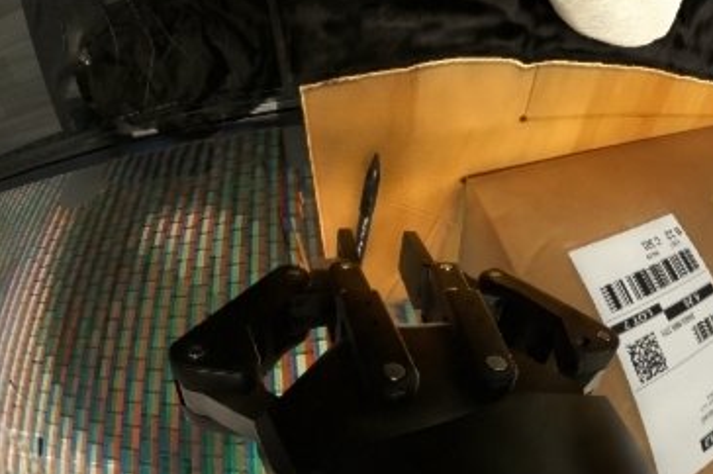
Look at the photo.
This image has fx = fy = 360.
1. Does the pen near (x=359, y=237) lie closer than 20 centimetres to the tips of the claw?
Yep.
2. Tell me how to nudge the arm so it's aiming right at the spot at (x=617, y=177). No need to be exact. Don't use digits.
Right: nineteen centimetres, up: three centimetres.
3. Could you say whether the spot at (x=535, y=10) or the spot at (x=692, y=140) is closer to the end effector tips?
The spot at (x=535, y=10).
